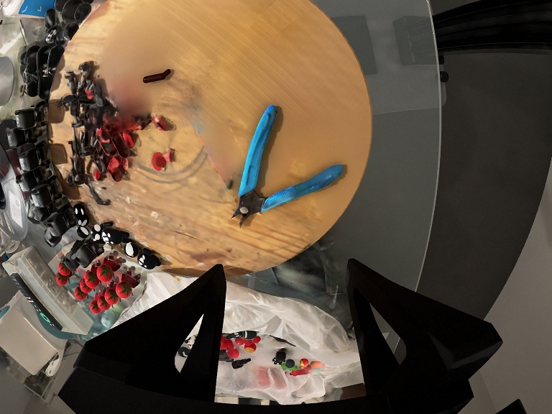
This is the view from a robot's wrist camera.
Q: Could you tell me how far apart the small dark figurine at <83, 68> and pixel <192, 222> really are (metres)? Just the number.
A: 0.218
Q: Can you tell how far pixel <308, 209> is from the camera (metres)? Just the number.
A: 0.254
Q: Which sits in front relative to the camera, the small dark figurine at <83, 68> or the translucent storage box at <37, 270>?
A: small dark figurine
